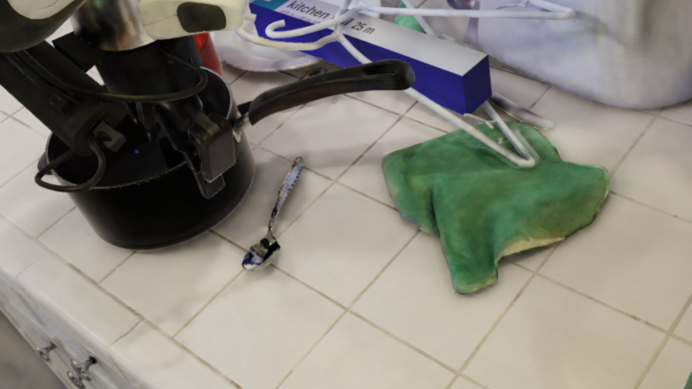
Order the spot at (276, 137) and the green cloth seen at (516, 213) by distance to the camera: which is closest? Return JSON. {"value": "green cloth seen at (516, 213)"}
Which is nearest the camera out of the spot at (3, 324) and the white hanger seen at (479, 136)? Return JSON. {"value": "white hanger seen at (479, 136)"}
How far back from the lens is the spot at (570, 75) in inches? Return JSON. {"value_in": 29.8}
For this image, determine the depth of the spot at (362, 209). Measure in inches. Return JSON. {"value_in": 28.2}
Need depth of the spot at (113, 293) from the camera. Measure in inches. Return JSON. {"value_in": 27.7}
